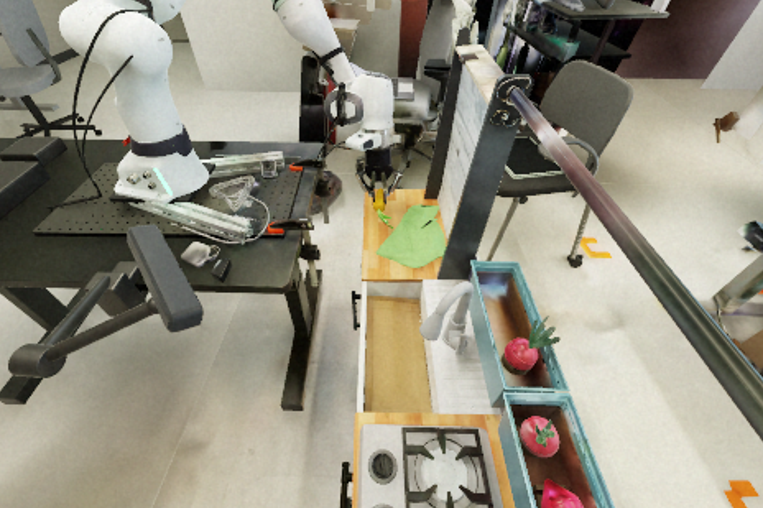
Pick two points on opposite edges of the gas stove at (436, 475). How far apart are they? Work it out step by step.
Real size ≈ 23.3 cm
Edge pixels: (358, 475), (496, 475)
Size in the image = 496 − 358 = 138 px
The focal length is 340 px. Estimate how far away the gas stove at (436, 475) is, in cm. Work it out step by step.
Depth = focal length × real size ÷ size in the image = 340 × 23.3 ÷ 138 = 57.4 cm
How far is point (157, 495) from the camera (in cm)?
102.1
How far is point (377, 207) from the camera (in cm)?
99.9
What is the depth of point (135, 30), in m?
0.583
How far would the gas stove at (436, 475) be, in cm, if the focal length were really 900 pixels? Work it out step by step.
Depth = focal length × real size ÷ size in the image = 900 × 23.3 ÷ 138 = 152.0 cm
